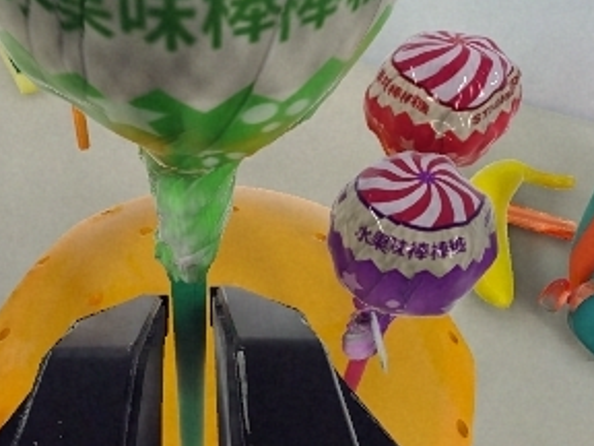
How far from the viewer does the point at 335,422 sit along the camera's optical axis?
3.9 cm

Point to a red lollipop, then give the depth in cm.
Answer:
(411, 98), 11.3 cm

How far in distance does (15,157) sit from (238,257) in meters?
0.435

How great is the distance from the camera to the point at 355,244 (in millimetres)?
95

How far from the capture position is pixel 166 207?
0.153 ft

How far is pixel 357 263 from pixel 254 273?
7.1 centimetres

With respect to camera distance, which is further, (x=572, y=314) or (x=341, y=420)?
(x=572, y=314)

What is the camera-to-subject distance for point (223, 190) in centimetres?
4.8

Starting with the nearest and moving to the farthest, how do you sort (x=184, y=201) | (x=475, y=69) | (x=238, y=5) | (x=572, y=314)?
(x=238, y=5) < (x=184, y=201) < (x=475, y=69) < (x=572, y=314)

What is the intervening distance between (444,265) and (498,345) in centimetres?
38.2

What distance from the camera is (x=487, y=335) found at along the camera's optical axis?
1.479ft

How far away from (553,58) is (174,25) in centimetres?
69.1

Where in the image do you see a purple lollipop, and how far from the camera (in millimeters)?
[394, 211], 92 millimeters

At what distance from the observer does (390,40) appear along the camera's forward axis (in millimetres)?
687

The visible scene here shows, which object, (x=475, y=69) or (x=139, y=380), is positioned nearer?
(x=139, y=380)

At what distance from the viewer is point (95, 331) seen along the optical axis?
1.96 inches

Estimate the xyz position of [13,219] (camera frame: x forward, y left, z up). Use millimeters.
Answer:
(463, 240, 3)

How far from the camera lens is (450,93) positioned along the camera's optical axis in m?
0.111

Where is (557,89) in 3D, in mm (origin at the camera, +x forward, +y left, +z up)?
(666, -263, 138)
